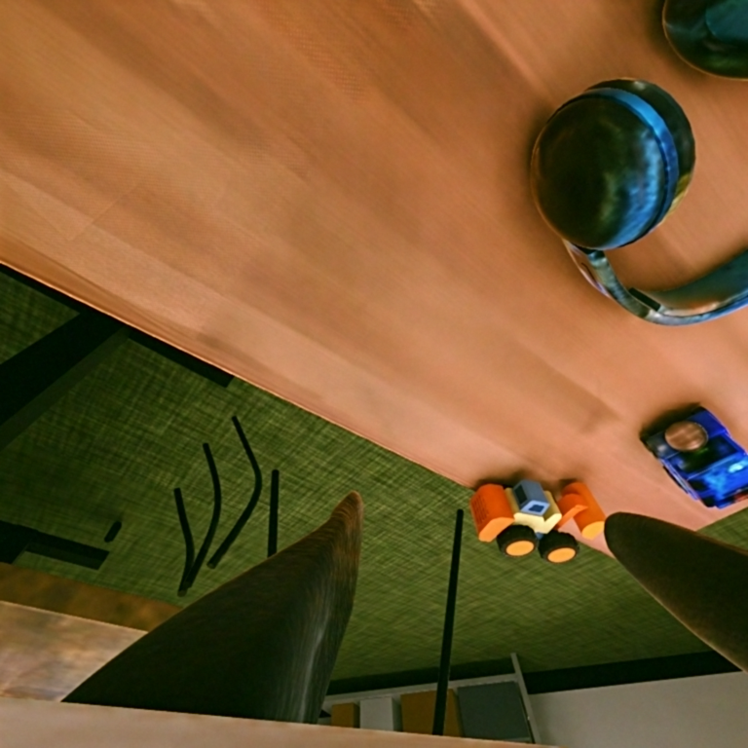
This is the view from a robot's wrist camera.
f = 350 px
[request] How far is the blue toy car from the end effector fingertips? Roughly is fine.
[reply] 23cm.
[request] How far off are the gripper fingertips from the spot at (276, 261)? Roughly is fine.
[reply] 17cm.
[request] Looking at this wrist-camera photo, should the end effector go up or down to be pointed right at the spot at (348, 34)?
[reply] Up.
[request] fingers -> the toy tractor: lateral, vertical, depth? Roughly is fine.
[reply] 9cm right, then 8cm down, then 18cm forward.
